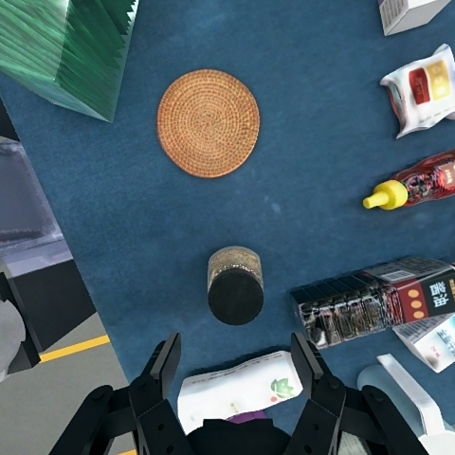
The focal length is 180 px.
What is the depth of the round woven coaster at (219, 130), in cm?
26.7
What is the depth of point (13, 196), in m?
0.393
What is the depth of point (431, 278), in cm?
24.1
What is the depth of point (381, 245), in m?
0.303
